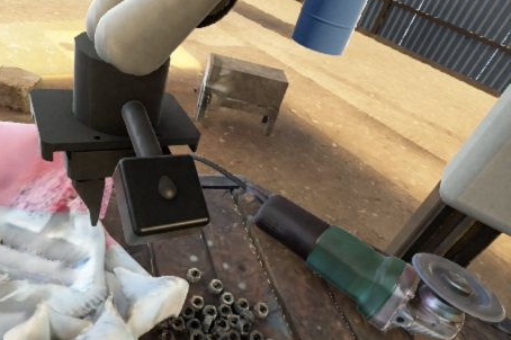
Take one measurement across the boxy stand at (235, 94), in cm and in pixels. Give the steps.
Real size ≈ 42.0 cm
Endpoints: (201, 86), (280, 105)
Apparent size = √((280 − 201)² + (105 − 86)²) = 81 px
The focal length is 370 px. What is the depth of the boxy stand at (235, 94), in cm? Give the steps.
Distance = focal length × real size ÷ apparent size = 370 × 42.0 ÷ 81 = 191.9 cm
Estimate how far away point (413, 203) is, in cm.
185.8
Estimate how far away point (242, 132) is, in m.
1.993
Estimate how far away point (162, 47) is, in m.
0.197
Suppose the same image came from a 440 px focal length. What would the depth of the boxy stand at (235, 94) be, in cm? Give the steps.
Distance = focal length × real size ÷ apparent size = 440 × 42.0 ÷ 81 = 228.1 cm
